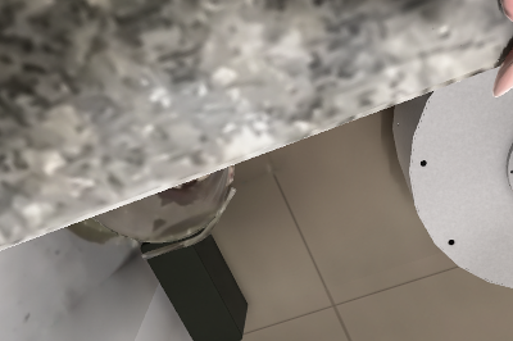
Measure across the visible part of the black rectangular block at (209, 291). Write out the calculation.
Actual size ≈ 16.0 cm
Endpoints: (174, 310), (234, 278)
Size in pixels = √((234 - 174)² + (310 - 278)²) = 68 px
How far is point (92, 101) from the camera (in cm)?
16.3
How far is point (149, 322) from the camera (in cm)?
119.6
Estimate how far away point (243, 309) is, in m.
1.35
